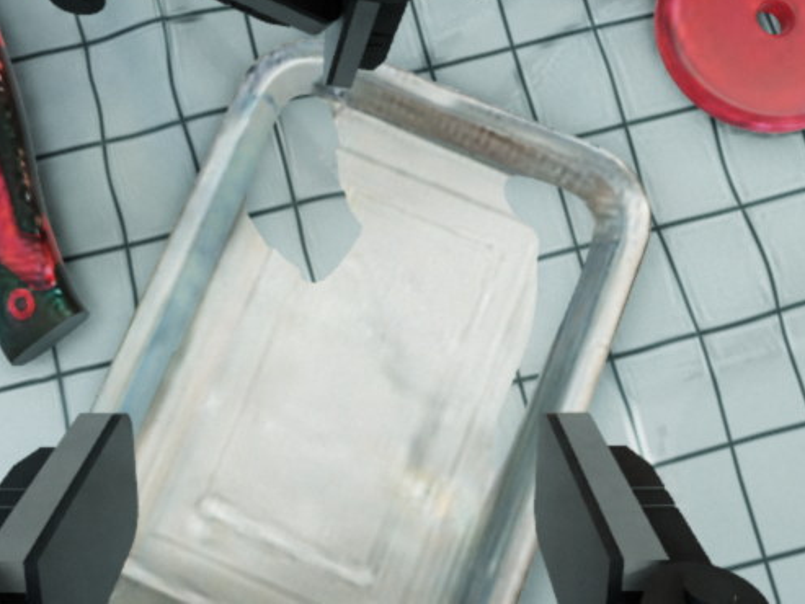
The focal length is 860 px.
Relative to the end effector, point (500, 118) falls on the right.
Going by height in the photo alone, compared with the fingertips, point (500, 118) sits higher.
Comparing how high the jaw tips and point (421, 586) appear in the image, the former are higher.
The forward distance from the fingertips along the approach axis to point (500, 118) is 23.7 cm.
